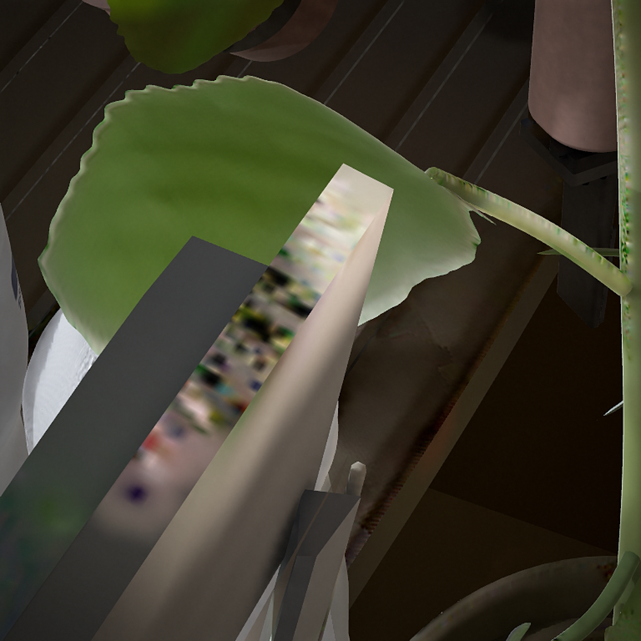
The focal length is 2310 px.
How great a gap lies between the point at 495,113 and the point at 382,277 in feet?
2.100

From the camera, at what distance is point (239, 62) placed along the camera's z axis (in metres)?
1.004

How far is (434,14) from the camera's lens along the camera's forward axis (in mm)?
1058

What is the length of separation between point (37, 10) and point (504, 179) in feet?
0.715

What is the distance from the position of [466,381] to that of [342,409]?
0.063 m

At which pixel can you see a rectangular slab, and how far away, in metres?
(179, 416), 0.190 metres

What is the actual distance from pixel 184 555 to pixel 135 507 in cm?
1.5

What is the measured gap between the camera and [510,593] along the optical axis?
641mm

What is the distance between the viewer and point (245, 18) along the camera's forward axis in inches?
22.93

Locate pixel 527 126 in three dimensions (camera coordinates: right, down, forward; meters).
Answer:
(0.079, -0.074, 0.880)

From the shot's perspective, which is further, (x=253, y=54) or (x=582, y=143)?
(x=253, y=54)

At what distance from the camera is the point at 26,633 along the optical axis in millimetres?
171

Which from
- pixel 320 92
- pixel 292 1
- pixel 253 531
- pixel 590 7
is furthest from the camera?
pixel 320 92

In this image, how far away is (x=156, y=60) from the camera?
0.576 metres

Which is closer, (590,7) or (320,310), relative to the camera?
(320,310)

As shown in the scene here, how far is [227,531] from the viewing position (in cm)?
21.2

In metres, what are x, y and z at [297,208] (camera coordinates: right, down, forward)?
(-0.004, -0.021, 0.424)

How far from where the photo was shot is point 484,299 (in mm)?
991
